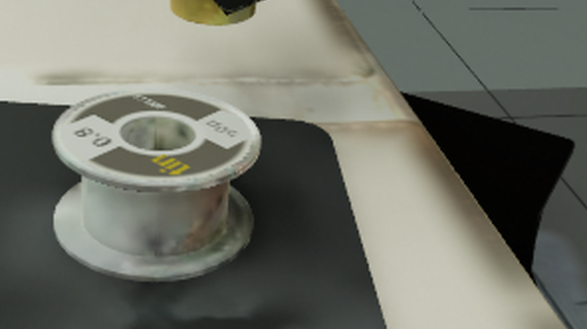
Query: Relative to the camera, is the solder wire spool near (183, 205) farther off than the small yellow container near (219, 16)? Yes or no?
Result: No
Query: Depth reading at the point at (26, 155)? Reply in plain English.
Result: The point at (26, 155) sits about 31.1 cm away.
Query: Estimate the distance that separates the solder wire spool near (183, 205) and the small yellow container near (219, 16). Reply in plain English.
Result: I get 8.6 cm.
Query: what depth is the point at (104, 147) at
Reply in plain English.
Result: Estimated at 26.1 cm.
